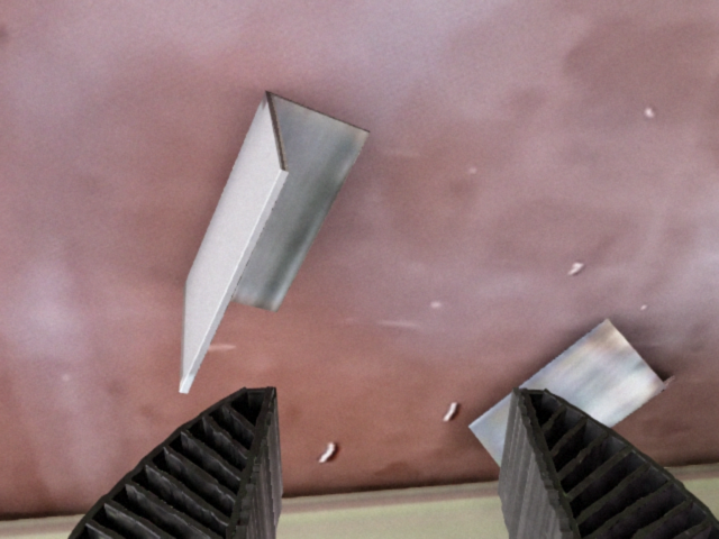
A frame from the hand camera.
> Would moving the gripper 200 mm in its pointing direction leave it still before the surface at 712,478?
No
> Does the surface at 715,498 appear on the left or right relative to the tool tip?
Right
> Determine if the end effector, advanced 50 mm along its pointing direction, would still be short of the surface at 416,492.
Yes
> How far does the surface at 715,498 lie from the point of view of this shot, in millimetres?
Approx. 257 mm
> Distance and direction, both horizontal and vertical, from the gripper's aim to the surface at 416,492, in millimetres?
Right: 13 mm / down: 97 mm
> What's the left-right separation from the fingertips to the surface at 712,478, in millimetres?
Right: 125 mm
